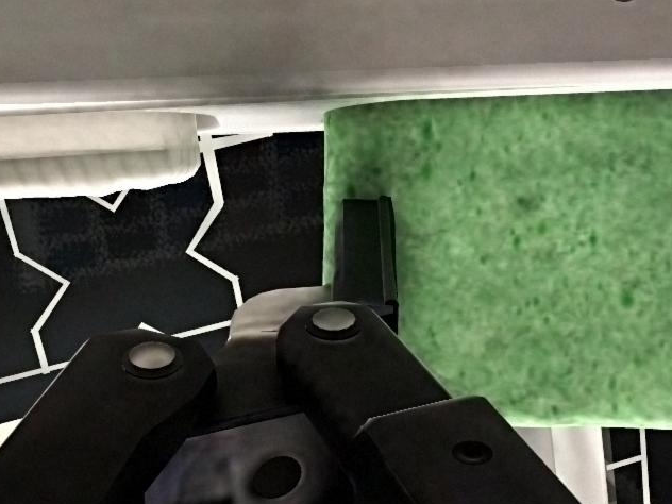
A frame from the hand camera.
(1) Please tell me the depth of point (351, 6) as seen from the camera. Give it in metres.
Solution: 0.128 metres
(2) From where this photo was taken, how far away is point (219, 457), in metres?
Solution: 0.117 metres
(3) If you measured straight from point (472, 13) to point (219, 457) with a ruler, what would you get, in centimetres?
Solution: 5.5 centimetres
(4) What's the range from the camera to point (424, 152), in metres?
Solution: 0.155 metres
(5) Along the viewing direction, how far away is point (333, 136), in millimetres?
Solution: 155 millimetres
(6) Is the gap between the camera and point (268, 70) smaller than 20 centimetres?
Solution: yes
